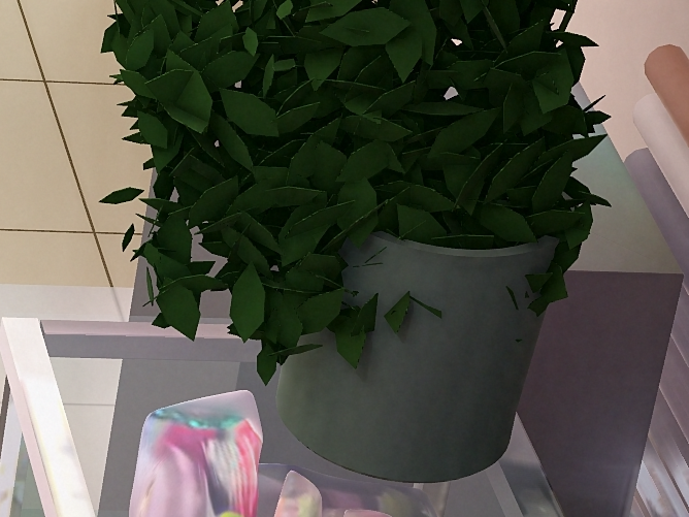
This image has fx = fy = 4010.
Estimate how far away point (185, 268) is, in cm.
335.5
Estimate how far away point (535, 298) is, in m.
3.422
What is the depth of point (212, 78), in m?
3.265
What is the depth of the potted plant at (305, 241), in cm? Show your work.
Real span ~ 36.9 cm
Edge pixels: (146, 241), (582, 241)
Apparent span = 582 - 146 = 436 px
Depth = focal length * real span / apparent span = 4010 * 36.9 / 436 = 339.4 cm
